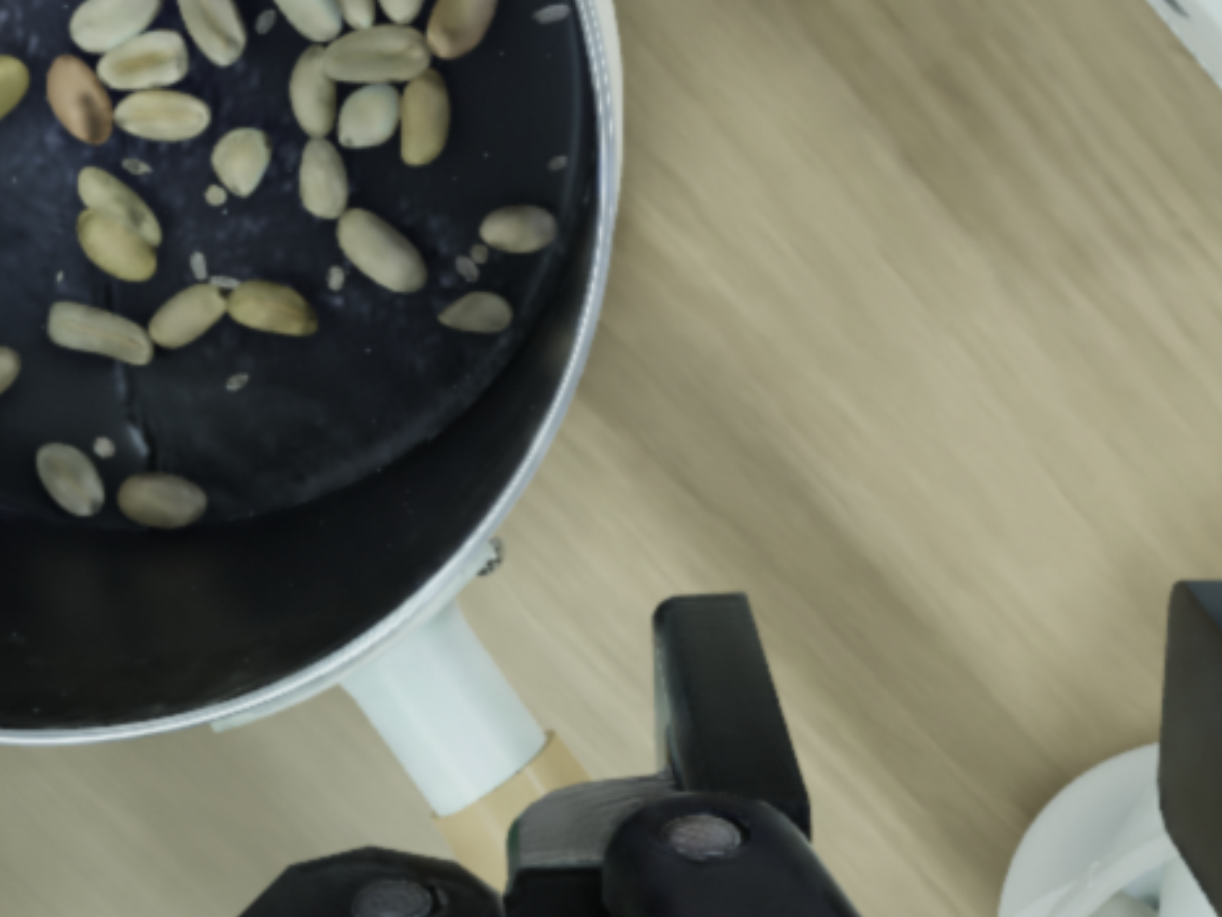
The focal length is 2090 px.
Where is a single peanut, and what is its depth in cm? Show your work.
Pixel: (95, 121)
Endpoints: (54, 63), (105, 140)
Span in pixels = √((105 − 54)² + (140 − 63)²) = 92 px
Real span ≈ 1.5 cm
Depth = focal length × real span ÷ span in pixels = 2090 × 1.5 ÷ 92 = 34.1 cm
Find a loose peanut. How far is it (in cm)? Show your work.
Pixel: (82, 326)
Endpoints: (50, 319), (153, 345)
Span in pixels = √((153 − 50)² + (345 − 319)²) = 106 px
Real span ≈ 1.8 cm
Depth = focal length × real span ÷ span in pixels = 2090 × 1.8 ÷ 106 = 35.5 cm
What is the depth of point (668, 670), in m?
0.152
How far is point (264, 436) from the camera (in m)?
0.359
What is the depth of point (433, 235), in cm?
35.0
